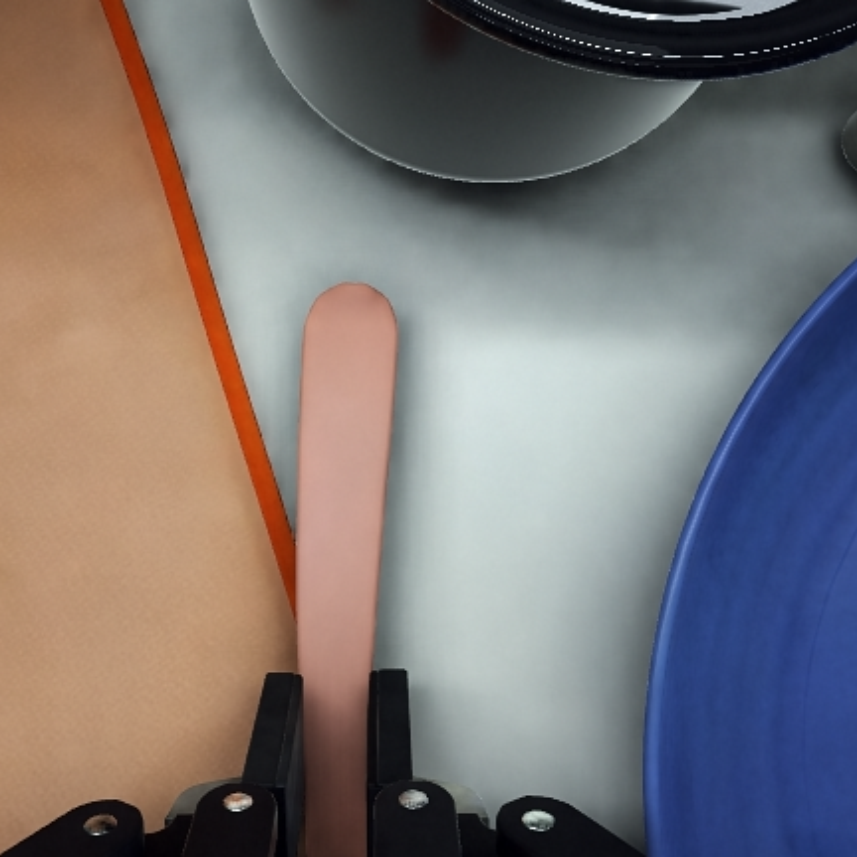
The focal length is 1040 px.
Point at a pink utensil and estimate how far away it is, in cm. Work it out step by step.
Position in the image: (348, 586)
Endpoints: (295, 567), (380, 572)
Span in pixels = sqrt((380 - 295)^2 + (572 - 567)^2) = 85 px
Physical span ≈ 1.6 cm
Distance = focal length * physical span / span in pixels = 1040 * 1.6 / 85 = 19.6 cm
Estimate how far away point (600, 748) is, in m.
0.208
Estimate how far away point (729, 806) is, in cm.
19.6
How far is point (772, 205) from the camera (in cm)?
22.4
